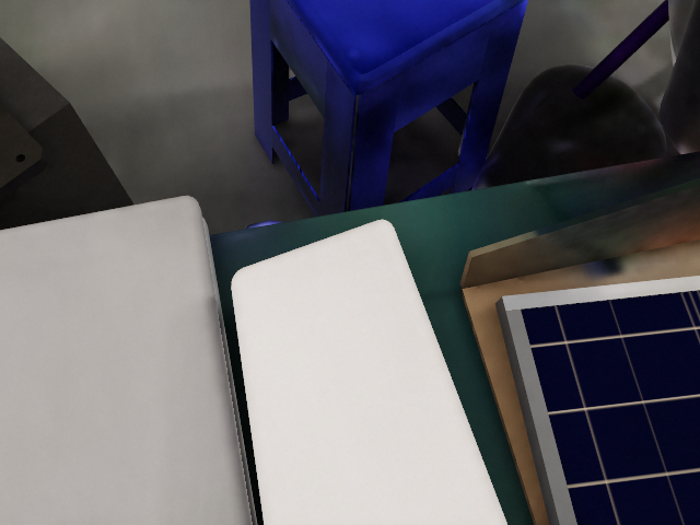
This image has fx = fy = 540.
Q: Find the depth of the white block @ (396, 439).
A: 233mm
Q: which one is more distant point (477, 294) or point (155, 181)
A: Point (155, 181)
Q: Point (490, 289) or point (407, 14): which one is nearer the camera?
A: Point (490, 289)
Q: What's the z-distance of point (622, 271) from the camera?
A: 340mm
Q: How much extra depth does point (389, 173) have over point (247, 482)?
A: 959mm
